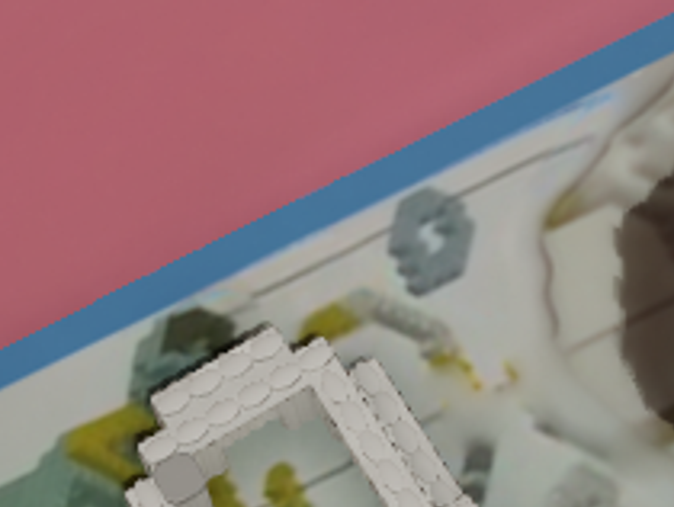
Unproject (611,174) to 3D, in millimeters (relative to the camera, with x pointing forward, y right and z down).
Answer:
(1029, 51, -15)

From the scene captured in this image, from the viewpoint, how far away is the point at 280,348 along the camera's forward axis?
1.004 m

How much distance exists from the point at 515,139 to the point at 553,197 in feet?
0.046

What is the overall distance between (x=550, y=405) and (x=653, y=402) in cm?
1.9

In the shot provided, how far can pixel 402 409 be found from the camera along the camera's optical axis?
1003 mm

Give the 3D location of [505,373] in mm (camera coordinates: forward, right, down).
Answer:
(1015, 31, 22)

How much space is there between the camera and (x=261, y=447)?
1014 mm

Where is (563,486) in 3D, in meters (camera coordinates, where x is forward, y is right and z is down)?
(1.005, 0.041, 0.042)

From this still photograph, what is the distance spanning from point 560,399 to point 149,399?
76mm

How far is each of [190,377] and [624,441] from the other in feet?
0.263

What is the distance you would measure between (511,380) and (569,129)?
0.051 metres

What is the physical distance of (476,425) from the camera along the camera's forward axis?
1012 millimetres

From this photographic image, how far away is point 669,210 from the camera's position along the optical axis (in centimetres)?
102.5

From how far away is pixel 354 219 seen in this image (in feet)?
3.381

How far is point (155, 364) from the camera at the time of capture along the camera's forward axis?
1.024m

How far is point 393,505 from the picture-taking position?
991 mm

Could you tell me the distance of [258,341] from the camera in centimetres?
100.4
